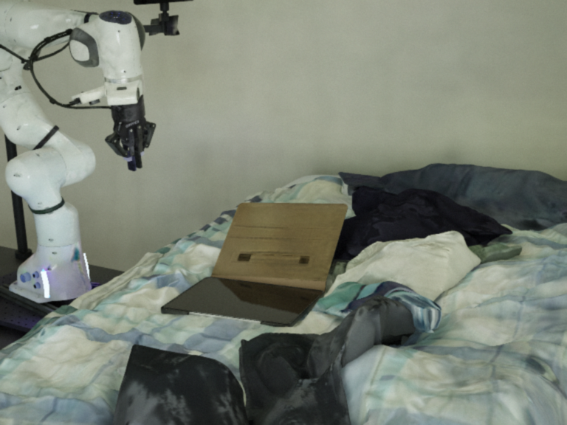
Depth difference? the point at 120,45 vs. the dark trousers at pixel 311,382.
0.52 m.
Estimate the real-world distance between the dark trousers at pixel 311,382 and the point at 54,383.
0.49 m.
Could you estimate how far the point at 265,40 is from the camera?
2.99 m.
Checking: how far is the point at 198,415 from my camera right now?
1.31 m.
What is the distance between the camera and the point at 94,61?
1.97 m.
